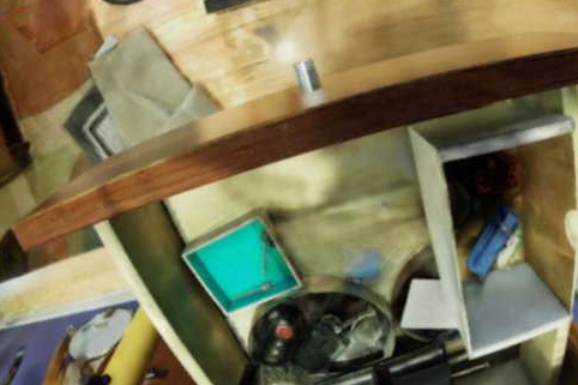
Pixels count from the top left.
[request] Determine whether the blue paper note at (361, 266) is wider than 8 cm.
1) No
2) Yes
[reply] 1
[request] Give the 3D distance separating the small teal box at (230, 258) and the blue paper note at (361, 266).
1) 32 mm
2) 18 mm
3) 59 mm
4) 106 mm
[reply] 4
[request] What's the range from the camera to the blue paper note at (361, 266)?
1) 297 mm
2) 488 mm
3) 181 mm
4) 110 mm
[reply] 1
